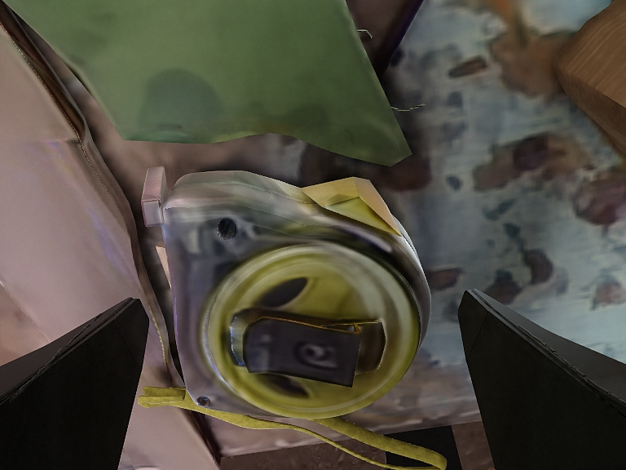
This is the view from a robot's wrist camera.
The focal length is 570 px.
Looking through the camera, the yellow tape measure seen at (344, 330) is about 13.8 cm away.
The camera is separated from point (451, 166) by 15.4 cm.
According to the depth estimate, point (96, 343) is 11.9 cm from the camera.
